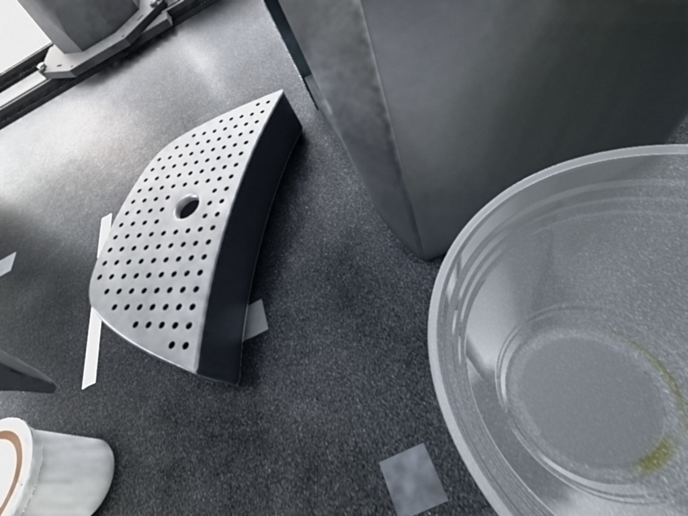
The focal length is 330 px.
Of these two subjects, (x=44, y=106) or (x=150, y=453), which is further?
(x=44, y=106)

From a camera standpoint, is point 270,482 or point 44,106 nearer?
point 270,482

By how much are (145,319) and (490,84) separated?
0.572 feet

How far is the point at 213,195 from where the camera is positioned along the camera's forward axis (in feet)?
0.643

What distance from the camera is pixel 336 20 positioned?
0.074 m

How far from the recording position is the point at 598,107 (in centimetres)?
11.1

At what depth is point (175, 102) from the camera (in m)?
0.348

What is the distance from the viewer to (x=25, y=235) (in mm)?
313

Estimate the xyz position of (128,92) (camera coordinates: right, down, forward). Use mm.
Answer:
(-260, -200, 402)

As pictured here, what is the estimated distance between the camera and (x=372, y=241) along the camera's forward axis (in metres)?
0.185

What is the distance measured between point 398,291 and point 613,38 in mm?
116

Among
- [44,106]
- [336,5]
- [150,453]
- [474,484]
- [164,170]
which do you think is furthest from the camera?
[44,106]

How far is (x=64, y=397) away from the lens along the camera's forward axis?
0.662 ft

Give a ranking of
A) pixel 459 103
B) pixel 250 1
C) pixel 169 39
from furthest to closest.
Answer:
pixel 169 39, pixel 250 1, pixel 459 103

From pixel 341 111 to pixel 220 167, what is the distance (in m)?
0.120

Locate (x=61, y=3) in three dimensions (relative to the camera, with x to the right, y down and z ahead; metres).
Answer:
(-0.344, -0.311, 0.406)

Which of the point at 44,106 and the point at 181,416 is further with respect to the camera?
the point at 44,106

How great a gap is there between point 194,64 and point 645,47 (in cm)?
41.4

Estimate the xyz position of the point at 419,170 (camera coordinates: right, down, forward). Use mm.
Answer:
(25, -29, 110)

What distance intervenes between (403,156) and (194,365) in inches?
4.70

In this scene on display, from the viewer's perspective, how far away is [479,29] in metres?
0.076

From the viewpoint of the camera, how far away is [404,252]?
6.90 inches

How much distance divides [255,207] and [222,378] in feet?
0.332
